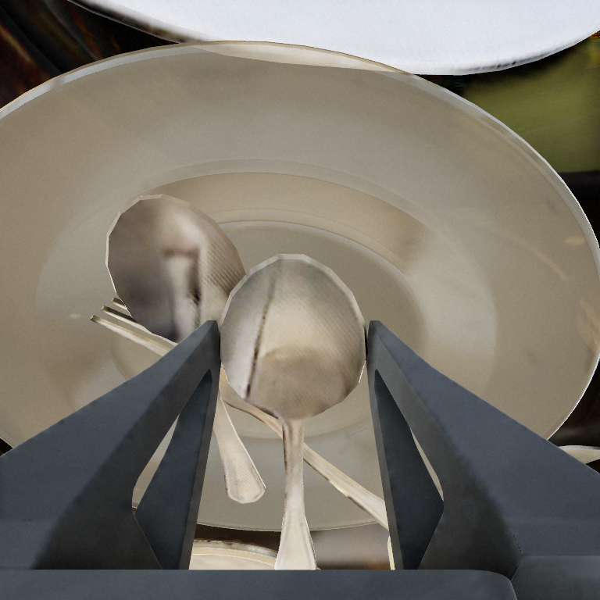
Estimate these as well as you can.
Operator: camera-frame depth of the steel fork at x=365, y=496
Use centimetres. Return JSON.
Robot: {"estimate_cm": 17.3}
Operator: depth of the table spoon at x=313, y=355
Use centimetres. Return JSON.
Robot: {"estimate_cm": 12.4}
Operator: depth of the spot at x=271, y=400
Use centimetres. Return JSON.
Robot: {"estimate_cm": 13.1}
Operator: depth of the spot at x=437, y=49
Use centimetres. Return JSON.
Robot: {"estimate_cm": 9.8}
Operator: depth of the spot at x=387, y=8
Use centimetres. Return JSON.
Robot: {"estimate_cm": 9.3}
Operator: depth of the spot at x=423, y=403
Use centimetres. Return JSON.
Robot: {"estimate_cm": 7.2}
